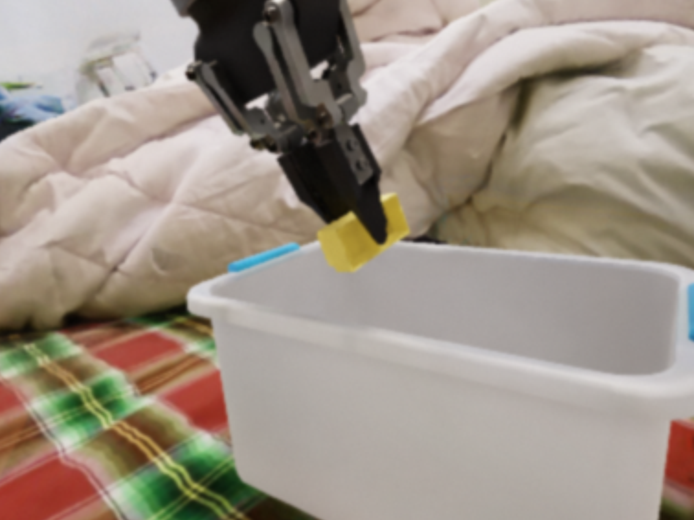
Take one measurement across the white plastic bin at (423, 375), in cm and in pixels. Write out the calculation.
Real size ≈ 23.0 cm
Opposite edges: (187, 301), (664, 468)
Size in the image = √((664 - 187)² + (468 - 301)²) = 505 px
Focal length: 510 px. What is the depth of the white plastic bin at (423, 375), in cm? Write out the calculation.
Depth = focal length × real size / size in the image = 510 × 23.0 / 505 = 23.2 cm
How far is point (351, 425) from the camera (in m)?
0.257
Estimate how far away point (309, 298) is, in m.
0.403
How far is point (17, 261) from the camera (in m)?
0.603
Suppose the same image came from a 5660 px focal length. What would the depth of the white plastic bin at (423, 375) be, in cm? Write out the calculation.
Depth = focal length × real size / size in the image = 5660 × 23.0 / 505 = 257.8 cm
